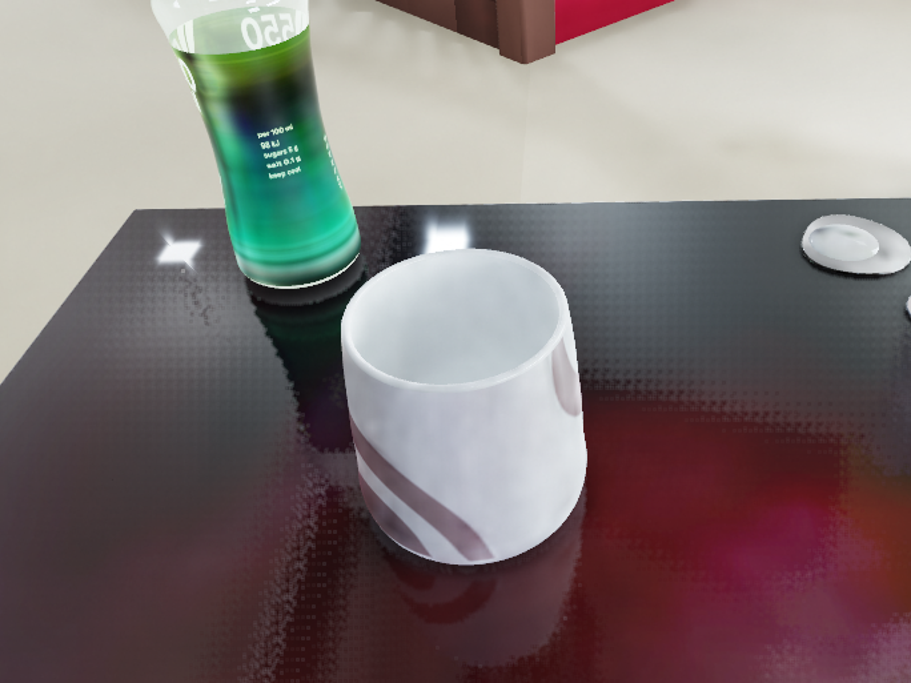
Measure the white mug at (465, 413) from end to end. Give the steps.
Actual size ≈ 12.4 cm
Endpoints: (445, 250), (485, 563)
Size in pixels = √((485 - 445)² + (563 - 250)²) = 316 px
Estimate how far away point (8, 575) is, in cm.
32.2
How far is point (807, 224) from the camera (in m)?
0.483
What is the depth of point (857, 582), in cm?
30.0
